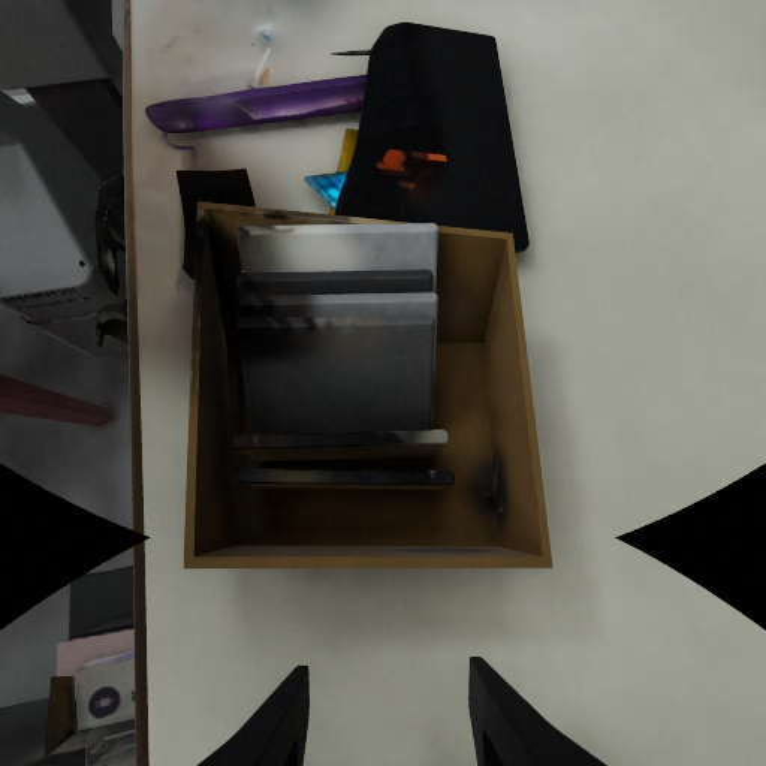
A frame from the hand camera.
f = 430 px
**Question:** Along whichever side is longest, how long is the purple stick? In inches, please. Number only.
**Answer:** 4.5

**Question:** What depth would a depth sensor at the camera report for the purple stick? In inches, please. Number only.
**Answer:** 9.1

